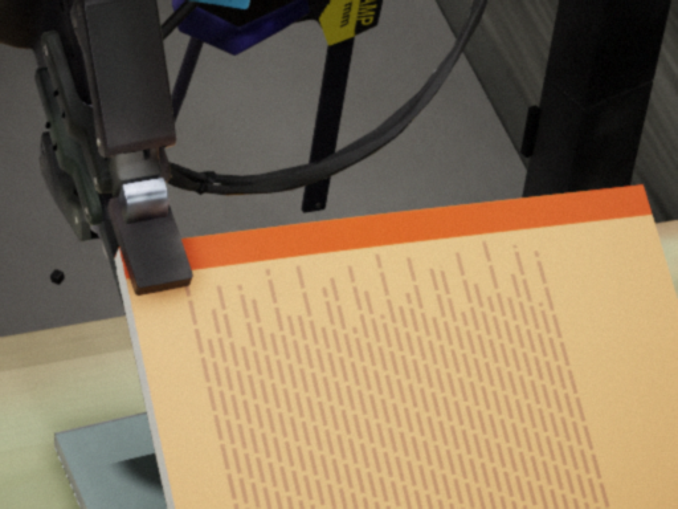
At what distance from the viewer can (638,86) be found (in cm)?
187.9

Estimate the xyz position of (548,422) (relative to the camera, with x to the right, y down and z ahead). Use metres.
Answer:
(0.077, 0.061, 0.979)

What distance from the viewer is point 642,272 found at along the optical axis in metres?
1.015

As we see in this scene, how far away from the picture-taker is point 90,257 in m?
2.520

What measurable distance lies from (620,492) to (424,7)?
190.8 cm

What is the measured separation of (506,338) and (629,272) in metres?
0.060

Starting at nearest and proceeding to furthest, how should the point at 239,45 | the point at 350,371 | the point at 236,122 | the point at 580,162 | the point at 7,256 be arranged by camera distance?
the point at 350,371, the point at 239,45, the point at 580,162, the point at 7,256, the point at 236,122

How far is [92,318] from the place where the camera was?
8.076ft

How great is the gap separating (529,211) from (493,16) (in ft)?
6.073

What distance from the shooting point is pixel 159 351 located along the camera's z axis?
95.5cm

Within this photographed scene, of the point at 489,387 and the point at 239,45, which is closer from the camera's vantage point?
the point at 489,387

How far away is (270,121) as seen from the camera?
2.689 metres

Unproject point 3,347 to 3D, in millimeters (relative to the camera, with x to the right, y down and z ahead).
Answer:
(-137, 38, 1089)

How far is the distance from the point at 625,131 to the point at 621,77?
5.9cm

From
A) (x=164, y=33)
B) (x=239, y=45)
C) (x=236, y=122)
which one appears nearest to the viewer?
(x=164, y=33)

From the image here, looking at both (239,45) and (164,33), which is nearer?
(164,33)

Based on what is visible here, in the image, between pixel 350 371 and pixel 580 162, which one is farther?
pixel 580 162

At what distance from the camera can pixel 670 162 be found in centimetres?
270.1

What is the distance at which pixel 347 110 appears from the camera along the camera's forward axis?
2713 millimetres

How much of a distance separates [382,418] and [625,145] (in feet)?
3.211

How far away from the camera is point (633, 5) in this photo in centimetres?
181.2

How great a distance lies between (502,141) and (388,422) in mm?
1752

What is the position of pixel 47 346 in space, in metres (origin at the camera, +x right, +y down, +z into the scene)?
(-0.120, 0.038, 1.092)
